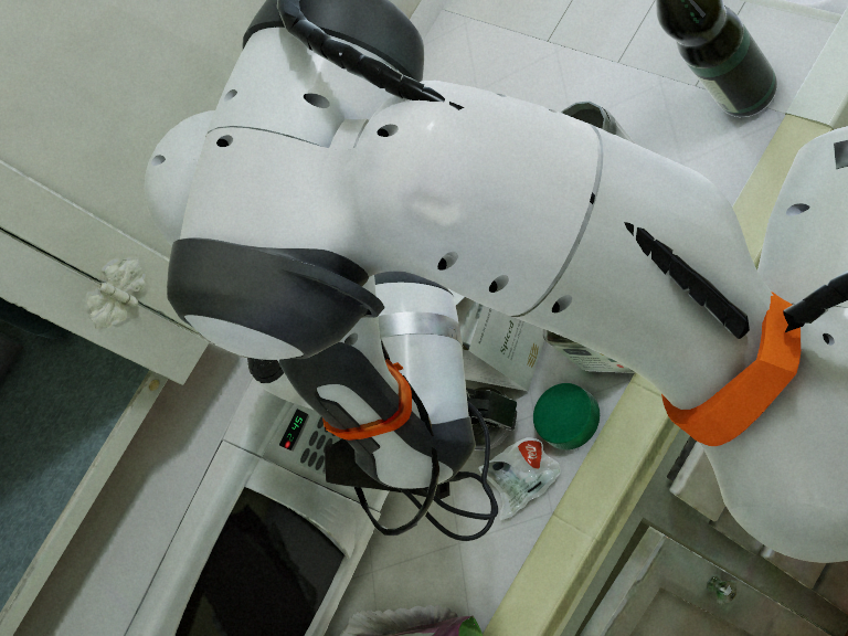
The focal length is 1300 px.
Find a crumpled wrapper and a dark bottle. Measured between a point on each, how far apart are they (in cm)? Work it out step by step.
Crumpled wrapper: at (507, 472), depth ≈ 134.7 cm
Dark bottle: at (698, 41), depth ≈ 124.3 cm
Offset across the image ≈ 45.9 cm
Depth offset = 134.7 - 124.3 = 10.4 cm
Distance = √(offset across the image² + depth offset²) = √(45.9² + 10.4²) = 47.1 cm
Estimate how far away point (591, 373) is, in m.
1.345
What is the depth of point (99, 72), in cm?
99.7
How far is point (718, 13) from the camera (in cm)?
122.6
